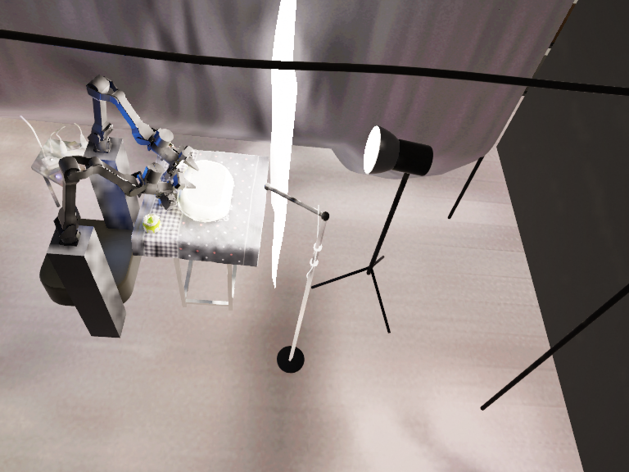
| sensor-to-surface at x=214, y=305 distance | 2.70 meters |
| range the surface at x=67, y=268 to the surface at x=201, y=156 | 0.73 meters |
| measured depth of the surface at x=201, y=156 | 2.34 meters |
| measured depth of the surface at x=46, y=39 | 0.93 meters |
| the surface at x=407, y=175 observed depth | 2.11 meters |
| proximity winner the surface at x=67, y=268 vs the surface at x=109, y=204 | the surface at x=67, y=268 |
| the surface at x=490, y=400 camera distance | 2.49 meters |
